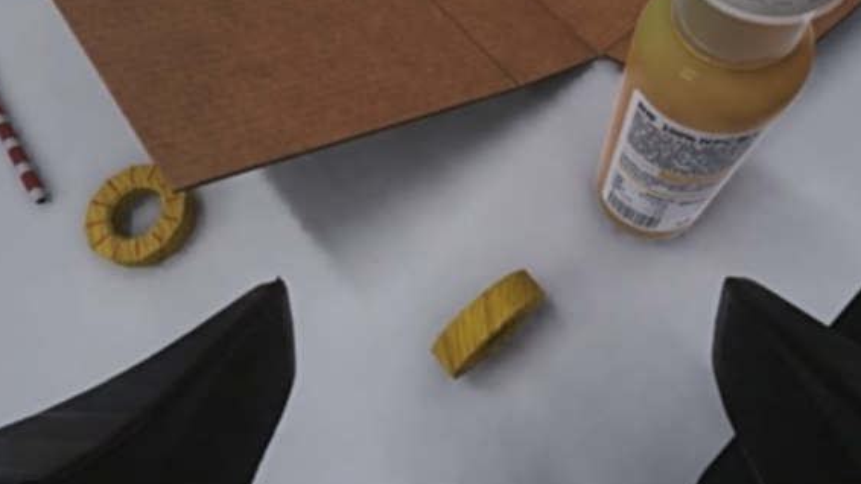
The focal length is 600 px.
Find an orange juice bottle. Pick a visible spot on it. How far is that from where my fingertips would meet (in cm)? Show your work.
Where the fingertips would meet: at (501, 315), depth ≈ 12.7 cm
Orange juice bottle: at (695, 142), depth ≈ 19.0 cm
Forward = object depth - fingertip depth = 19.0 - 12.7 = 6.3 cm
Right of the fingertips ≈ 6.4 cm
Down from the fingertips ≈ -3.8 cm
Total distance = sqrt(forward^2 + right^2 + down^2) = sqrt(6.3^2 + 6.4^2 + (-3.8)^2) = 9.8 cm
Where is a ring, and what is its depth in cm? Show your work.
Location: (172, 233)
Edge pixels: (97, 191), (182, 245)
Size in the image = sqrt((182 - 97)^2 + (245 - 191)^2) = 101 px
True size ≈ 5.4 cm
Depth = focal length * true size / size in the image = 600 * 5.4 / 101 = 32.1 cm
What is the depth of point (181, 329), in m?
0.295
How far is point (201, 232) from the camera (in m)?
0.315
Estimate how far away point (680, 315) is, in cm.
27.8
